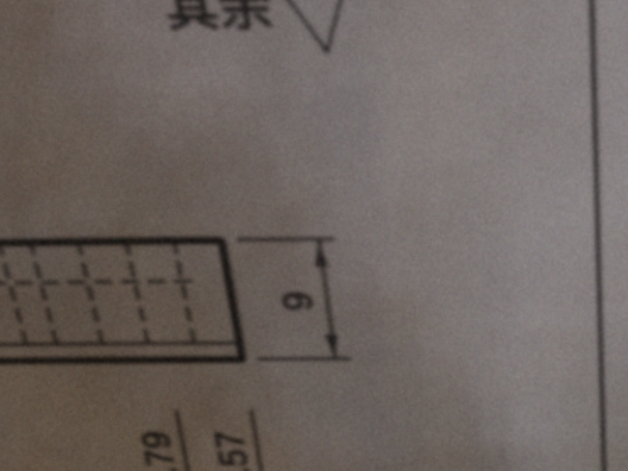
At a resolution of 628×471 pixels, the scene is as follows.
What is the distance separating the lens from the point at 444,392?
0.300 ft

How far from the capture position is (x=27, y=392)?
9.7cm

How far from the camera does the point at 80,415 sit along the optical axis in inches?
3.85

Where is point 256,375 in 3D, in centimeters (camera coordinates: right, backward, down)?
(-0.4, -9.4, 0.9)

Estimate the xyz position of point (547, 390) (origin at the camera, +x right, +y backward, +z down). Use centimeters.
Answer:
(1.5, -9.0, 1.0)

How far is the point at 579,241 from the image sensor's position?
84 millimetres

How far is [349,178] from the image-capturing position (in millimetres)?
84

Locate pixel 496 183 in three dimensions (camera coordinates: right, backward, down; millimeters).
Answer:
(11, -83, -3)

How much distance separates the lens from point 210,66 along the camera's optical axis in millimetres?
82

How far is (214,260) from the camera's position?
3.52 inches

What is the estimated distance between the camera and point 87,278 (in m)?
0.092

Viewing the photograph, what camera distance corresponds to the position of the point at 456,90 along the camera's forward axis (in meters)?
0.080
